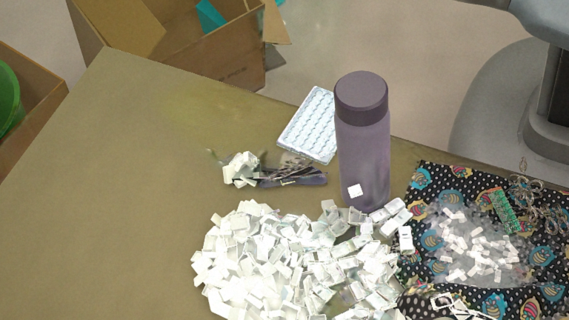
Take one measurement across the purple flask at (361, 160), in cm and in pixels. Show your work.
True size ~ 7.2 cm
Endpoints: (337, 162), (390, 159)
Size in the image = sqrt((390 - 337)**2 + (162 - 159)**2) = 53 px
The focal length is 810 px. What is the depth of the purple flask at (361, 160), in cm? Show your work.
Distance = focal length * true size / size in the image = 810 * 7.2 / 53 = 110.0 cm
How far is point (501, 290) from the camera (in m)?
1.064
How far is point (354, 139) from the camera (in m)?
1.046
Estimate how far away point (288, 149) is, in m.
1.277
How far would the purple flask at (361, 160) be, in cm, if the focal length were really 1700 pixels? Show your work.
Distance = focal length * true size / size in the image = 1700 * 7.2 / 53 = 230.9 cm
